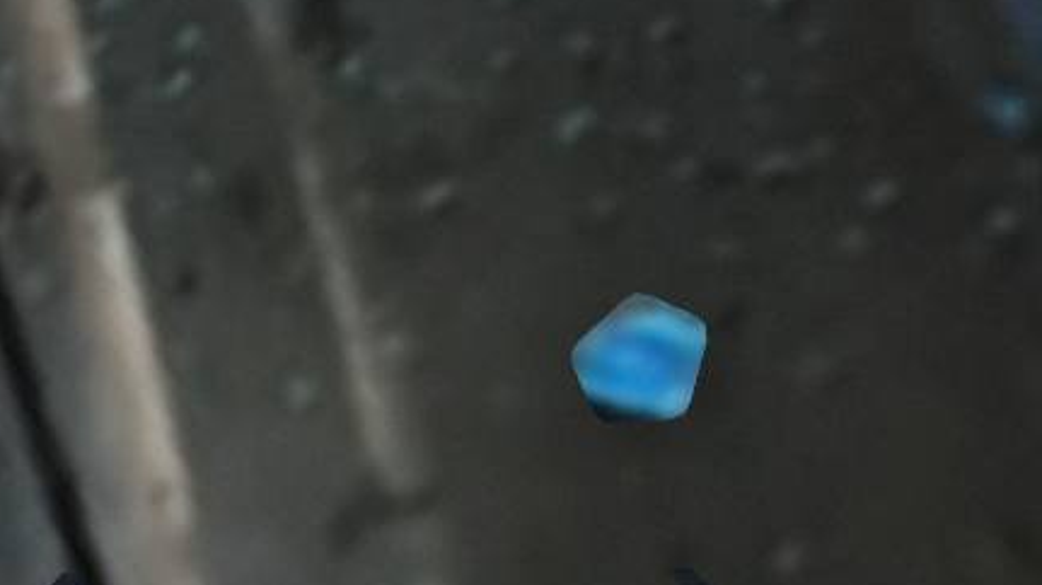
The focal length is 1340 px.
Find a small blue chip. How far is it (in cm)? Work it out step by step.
Position in the image: (622, 387)
Edges: (617, 425), (652, 297)
Size in pixels = sqrt((652 - 617)**2 + (425 - 297)**2) = 133 px
Actual size ~ 1.7 cm
Depth = focal length * actual size / size in pixels = 1340 * 1.7 / 133 = 17.1 cm
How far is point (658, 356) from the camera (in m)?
0.174
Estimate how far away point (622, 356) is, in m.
0.175
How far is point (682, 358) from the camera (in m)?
0.173
